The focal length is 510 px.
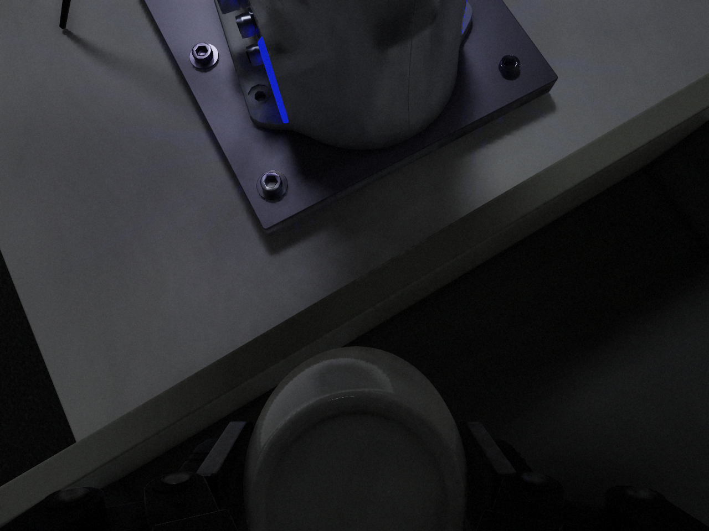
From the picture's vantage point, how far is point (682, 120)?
292 mm

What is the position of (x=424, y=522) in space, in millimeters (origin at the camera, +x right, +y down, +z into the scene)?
(15, 54, 106)

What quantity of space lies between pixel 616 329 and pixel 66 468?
380 millimetres

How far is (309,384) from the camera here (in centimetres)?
12.6

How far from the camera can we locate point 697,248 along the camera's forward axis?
40.8 cm

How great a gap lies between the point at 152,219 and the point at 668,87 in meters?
0.409

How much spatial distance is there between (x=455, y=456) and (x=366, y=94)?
0.253m

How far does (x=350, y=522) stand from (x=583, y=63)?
0.408 meters

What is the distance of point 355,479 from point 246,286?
26.9cm

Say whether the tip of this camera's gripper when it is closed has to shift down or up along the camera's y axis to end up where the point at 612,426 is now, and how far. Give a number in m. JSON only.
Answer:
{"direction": "down", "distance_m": 0.065}

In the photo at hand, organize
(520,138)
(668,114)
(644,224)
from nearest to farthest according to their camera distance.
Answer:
1. (668,114)
2. (520,138)
3. (644,224)

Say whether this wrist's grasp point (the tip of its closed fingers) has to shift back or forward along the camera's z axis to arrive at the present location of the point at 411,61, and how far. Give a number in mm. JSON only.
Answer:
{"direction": "forward", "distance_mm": 144}

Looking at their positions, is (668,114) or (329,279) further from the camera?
(329,279)

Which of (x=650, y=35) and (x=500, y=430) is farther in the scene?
(x=650, y=35)

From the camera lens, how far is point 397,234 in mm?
372

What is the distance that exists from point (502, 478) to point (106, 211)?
0.354 metres

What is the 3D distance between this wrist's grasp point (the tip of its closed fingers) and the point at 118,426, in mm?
166

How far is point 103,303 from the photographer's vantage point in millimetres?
362

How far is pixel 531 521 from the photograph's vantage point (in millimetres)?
82

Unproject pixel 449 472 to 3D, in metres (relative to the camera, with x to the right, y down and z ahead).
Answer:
(0.020, 0.043, 0.106)

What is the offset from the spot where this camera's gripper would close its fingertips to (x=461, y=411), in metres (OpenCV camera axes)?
(0.081, 0.055, 0.231)

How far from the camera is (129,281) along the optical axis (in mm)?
365

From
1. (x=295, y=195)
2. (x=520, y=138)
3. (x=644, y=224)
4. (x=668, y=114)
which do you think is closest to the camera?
(x=668, y=114)

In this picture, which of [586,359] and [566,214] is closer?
[586,359]

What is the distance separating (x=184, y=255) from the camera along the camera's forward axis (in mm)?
369

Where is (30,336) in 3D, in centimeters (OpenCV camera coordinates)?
(-71.2, 15.5, 111.6)

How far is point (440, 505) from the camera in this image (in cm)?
10.7
